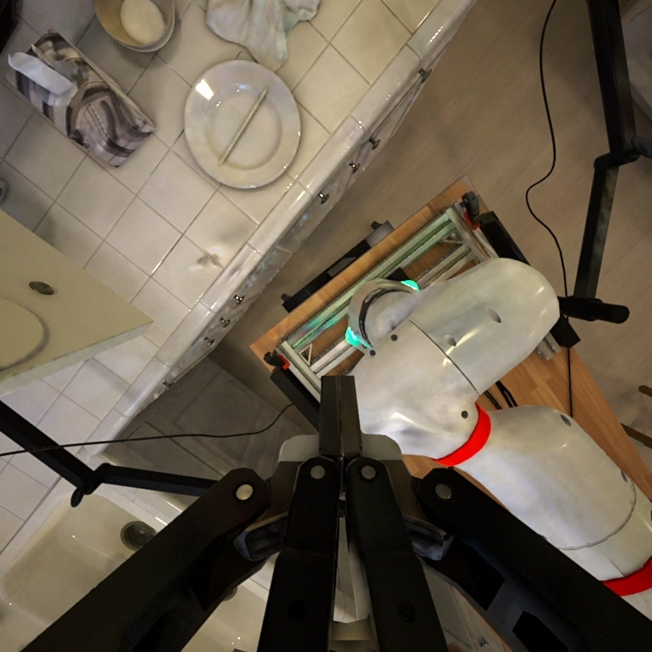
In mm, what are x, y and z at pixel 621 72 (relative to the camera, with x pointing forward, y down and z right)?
(436, -350, 408)

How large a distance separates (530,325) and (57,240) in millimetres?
819

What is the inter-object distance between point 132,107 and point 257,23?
0.267 m

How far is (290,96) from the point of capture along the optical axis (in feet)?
1.868

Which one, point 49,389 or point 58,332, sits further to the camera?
point 49,389

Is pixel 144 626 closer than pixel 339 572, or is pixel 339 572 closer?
pixel 144 626

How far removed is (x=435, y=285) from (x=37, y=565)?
4.240ft

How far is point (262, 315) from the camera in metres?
1.612

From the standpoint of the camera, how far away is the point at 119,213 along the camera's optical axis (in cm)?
62.6

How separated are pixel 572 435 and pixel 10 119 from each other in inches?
39.00

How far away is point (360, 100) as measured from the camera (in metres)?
0.597

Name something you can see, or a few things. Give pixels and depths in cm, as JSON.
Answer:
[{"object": "white tissue", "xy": [32, 67], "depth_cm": 42.6}, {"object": "cream-white bowl", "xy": [103, 14], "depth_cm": 52.0}]

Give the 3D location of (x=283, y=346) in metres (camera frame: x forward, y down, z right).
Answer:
(0.699, 0.046, -0.095)

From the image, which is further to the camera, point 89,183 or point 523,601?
point 89,183

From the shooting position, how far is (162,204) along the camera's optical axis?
0.624 meters

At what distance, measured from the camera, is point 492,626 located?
0.250 feet

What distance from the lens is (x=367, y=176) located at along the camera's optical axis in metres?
1.493

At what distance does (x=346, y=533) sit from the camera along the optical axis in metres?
0.091
